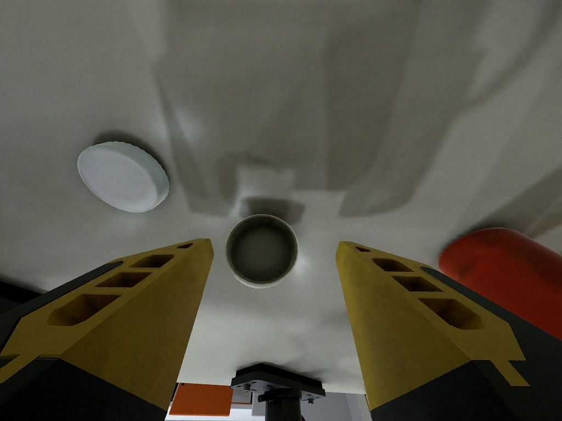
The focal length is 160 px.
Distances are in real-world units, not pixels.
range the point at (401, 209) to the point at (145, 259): 14 cm
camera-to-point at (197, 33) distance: 6 cm
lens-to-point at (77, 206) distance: 10 cm
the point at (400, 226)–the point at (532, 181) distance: 7 cm
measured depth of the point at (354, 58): 7 cm
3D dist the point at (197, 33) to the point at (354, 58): 6 cm
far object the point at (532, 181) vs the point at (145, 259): the point at (532, 181)
